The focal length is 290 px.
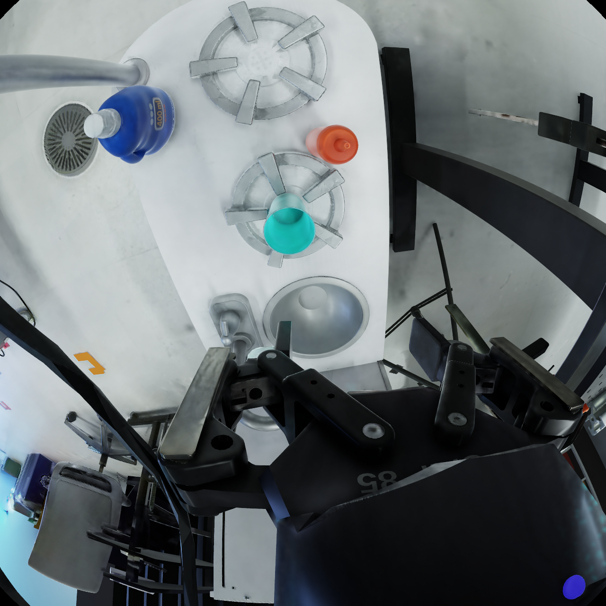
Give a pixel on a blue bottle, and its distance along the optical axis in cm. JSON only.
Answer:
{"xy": [147, 123], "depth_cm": 18.9}

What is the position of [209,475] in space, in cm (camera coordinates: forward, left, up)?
(6.2, 2.4, -4.5)

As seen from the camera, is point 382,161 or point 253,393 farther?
point 382,161

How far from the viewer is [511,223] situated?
322 mm

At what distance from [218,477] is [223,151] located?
308mm

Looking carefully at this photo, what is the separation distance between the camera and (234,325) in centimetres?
37.3

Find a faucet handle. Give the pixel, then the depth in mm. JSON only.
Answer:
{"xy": [229, 317], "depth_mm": 376}

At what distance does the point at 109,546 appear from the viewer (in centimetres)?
83.8

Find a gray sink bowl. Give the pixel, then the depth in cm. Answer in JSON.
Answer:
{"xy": [308, 304], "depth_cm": 49.2}

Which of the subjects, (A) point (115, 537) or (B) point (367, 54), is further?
(A) point (115, 537)

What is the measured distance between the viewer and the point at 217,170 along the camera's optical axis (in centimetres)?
28.9

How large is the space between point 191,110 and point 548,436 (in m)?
0.371

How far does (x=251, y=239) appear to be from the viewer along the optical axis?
1.093 ft

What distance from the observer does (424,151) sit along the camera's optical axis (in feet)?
1.732

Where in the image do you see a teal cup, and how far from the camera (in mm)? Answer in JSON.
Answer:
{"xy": [282, 219], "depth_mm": 318}

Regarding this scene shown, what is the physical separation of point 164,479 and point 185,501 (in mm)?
10

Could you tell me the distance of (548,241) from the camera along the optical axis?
25.6cm

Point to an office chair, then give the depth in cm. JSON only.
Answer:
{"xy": [87, 493], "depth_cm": 98.4}

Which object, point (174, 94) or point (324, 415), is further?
point (174, 94)

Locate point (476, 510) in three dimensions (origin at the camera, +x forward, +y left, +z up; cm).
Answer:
(2.7, -2.4, -2.8)

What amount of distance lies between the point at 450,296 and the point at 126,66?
0.831 metres

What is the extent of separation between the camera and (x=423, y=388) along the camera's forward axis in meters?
0.094
